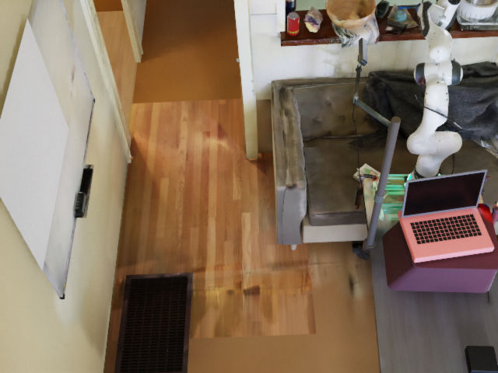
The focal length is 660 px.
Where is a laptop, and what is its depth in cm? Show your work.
Position in the image: (447, 228)
Endpoints: (439, 175), (451, 257)
Span in pixels = √((451 - 439)² + (257 - 175)²) = 83 px
True span ≈ 36.6 cm
Depth = focal length · true span / span in pixels = 660 · 36.6 / 83 = 291.0 cm
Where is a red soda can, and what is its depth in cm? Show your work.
Position in the image: (291, 24)
Endpoints: (293, 12), (293, 35)
Span in pixels = 35 - 12 = 23 px
True span ≈ 12.7 cm
Depth = focal length · true span / span in pixels = 660 · 12.7 / 23 = 364.4 cm
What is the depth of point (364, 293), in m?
3.918
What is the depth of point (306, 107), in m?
3.985
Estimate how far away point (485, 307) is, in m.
3.035
